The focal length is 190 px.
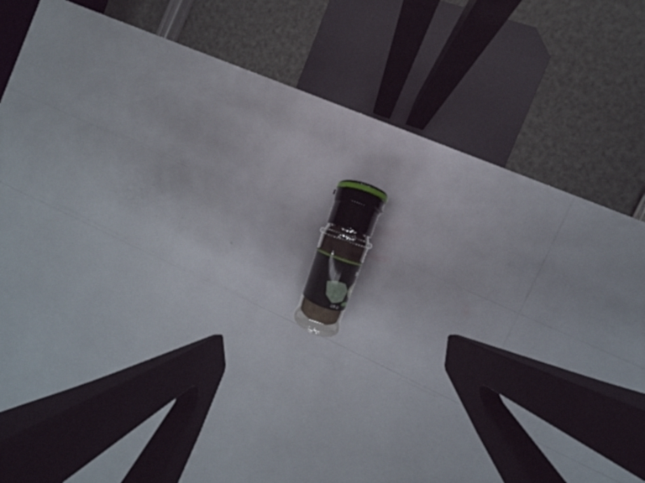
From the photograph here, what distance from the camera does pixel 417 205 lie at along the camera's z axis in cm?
16.7

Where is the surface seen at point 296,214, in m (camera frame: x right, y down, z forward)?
(-0.024, -0.025, 0.175)

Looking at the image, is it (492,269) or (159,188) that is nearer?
(492,269)

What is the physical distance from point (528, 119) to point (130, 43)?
44.32 inches

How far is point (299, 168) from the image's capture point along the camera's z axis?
0.576 feet

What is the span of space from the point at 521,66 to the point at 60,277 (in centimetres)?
97.4

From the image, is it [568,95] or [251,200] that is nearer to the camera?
[251,200]

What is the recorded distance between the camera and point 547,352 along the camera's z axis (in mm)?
158

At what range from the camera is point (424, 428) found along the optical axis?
0.17 metres

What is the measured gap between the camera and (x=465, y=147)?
0.50m

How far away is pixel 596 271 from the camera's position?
0.16 metres

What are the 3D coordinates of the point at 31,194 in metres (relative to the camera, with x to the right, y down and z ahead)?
(-0.301, -0.049, 0.197)

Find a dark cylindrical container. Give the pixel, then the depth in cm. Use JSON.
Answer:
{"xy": [363, 199], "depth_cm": 13.0}

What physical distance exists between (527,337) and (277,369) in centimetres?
21.7

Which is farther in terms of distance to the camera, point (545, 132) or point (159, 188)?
point (545, 132)

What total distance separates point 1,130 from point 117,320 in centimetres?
23.8

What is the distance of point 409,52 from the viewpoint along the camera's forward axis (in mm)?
343

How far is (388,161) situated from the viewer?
169 millimetres
